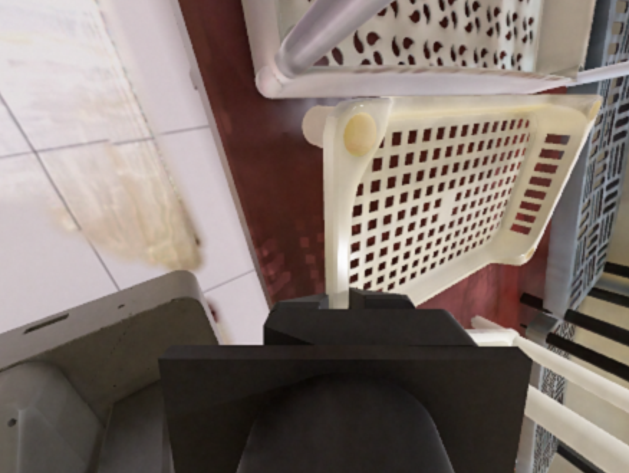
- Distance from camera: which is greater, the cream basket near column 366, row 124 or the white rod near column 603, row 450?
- The white rod
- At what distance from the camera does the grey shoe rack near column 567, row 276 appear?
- 13.8 inches
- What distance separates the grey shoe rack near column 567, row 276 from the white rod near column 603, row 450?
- 12.3 inches
